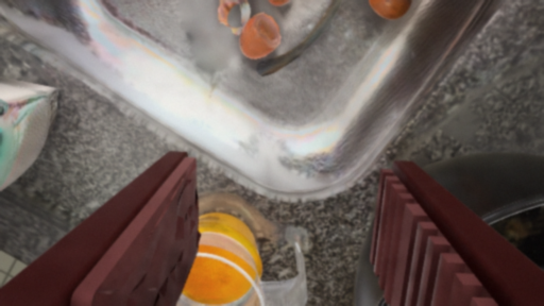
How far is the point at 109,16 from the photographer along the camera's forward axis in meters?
0.453

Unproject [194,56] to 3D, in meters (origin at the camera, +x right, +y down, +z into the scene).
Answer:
(-0.094, -0.117, 0.467)

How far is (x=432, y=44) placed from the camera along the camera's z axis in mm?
363

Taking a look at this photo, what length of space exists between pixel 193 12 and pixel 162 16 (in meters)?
0.039

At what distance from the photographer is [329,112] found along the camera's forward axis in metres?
0.478

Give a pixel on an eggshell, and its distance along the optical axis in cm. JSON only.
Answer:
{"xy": [264, 41], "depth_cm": 41.9}

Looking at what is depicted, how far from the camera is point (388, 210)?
0.068m

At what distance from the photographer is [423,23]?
398mm

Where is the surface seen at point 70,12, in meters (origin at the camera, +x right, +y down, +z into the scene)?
(-0.215, -0.150, 0.408)

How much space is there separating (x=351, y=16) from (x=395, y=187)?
0.424 metres

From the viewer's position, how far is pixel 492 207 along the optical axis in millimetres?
184

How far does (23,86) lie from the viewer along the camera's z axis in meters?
0.311

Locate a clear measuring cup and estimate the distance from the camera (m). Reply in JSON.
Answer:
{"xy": [275, 294], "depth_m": 0.292}

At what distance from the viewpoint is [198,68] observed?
470 millimetres

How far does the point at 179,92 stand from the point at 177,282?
375mm

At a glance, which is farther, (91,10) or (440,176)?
(91,10)

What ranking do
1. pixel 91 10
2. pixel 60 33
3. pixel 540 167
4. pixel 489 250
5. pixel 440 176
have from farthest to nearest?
pixel 91 10 → pixel 60 33 → pixel 440 176 → pixel 540 167 → pixel 489 250

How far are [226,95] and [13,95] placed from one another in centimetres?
24.1

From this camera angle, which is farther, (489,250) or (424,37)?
(424,37)
